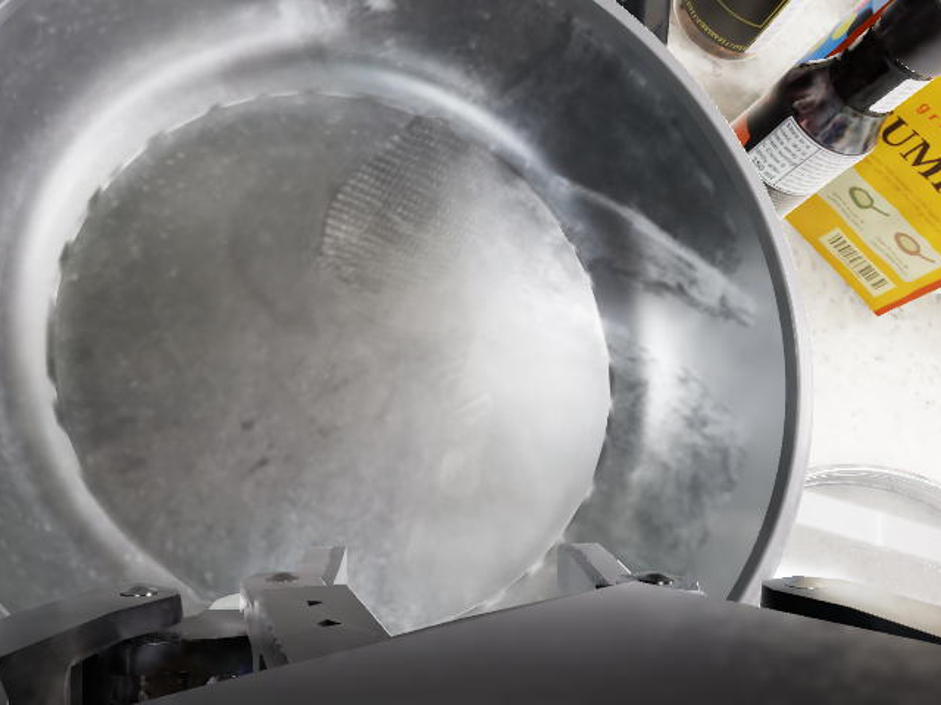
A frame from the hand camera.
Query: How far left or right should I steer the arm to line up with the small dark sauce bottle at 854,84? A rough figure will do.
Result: My estimate is 17 centimetres to the right.
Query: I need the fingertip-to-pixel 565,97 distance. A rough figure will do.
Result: 22 centimetres.
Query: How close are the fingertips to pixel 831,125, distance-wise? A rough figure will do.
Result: Pixel 831,125 is 29 centimetres away.
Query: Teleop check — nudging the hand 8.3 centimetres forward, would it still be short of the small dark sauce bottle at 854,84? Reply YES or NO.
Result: YES
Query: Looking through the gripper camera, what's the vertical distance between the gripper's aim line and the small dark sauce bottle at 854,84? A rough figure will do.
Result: Roughly 15 centimetres up.
